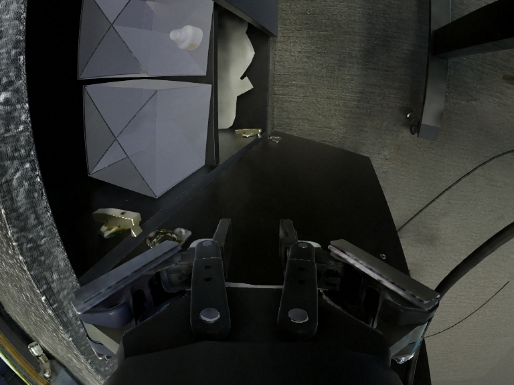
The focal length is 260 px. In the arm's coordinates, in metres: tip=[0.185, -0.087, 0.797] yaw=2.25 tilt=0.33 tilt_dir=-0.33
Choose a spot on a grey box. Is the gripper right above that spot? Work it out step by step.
Grey box: at (139, 152)
Where the gripper would land: (319, 111)
Gap right in the image ≈ -0.226 m
Gap up in the image ≈ 0.002 m
Image right, in the arm's axes = (cos(yaw), sin(yaw)) = (cos(2.25), sin(2.25)) = (-0.628, 0.778)
Image up, in the arm's axes = (-sin(yaw), cos(yaw)) = (-0.778, -0.628)
Move = gap right × image right + gap up × image up = -0.226 × (-0.628, 0.778) + 0.002 × (-0.778, -0.628) = (0.140, -0.177) m
New position = tip + move = (0.185, -0.087) + (0.140, -0.177) = (0.325, -0.264) m
Distance to move = √(0.140² + (-0.177)²) = 0.226 m
Lined up (within 0.02 m)? 0.226 ≥ 0.02, so no
